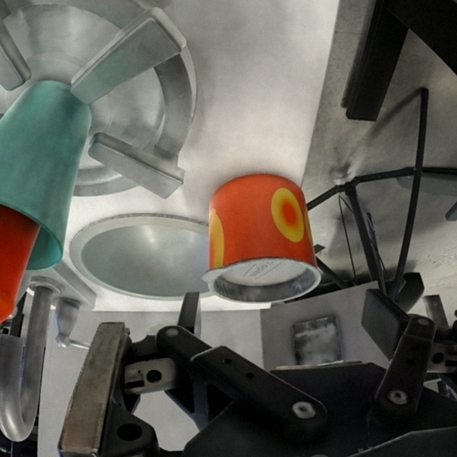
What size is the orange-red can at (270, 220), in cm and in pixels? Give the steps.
Actual size ~ 5.9 cm
Endpoints: (209, 221), (309, 220)
Apparent size = sqrt((309 - 209)**2 + (221 - 220)**2) = 100 px
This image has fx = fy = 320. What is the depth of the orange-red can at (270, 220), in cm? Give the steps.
Depth = focal length * actual size / apparent size = 320 * 5.9 / 100 = 18.9 cm
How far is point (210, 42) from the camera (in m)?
0.114
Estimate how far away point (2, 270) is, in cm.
7.7
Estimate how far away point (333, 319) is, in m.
0.554
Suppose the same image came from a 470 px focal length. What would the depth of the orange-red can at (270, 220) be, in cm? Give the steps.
Depth = focal length * actual size / apparent size = 470 * 5.9 / 100 = 27.7 cm
